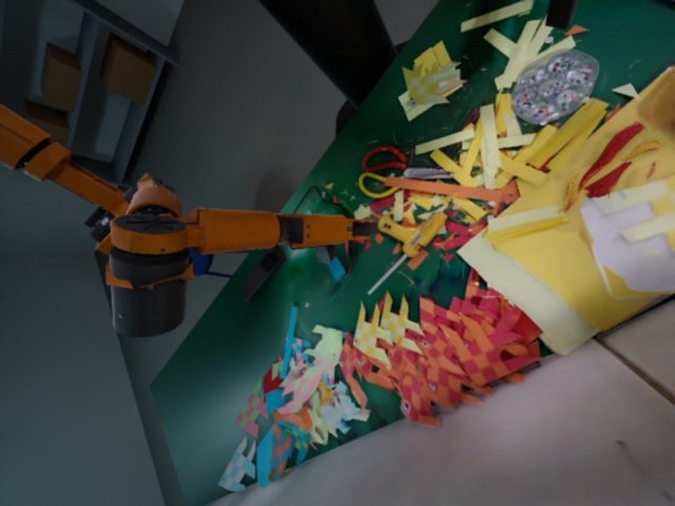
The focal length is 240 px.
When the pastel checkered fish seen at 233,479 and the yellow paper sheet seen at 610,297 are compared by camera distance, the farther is the pastel checkered fish.
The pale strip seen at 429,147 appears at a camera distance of 47 cm.
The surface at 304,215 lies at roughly 28 cm from the camera.
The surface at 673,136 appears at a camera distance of 31 cm.
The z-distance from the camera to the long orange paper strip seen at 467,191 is 44 cm.
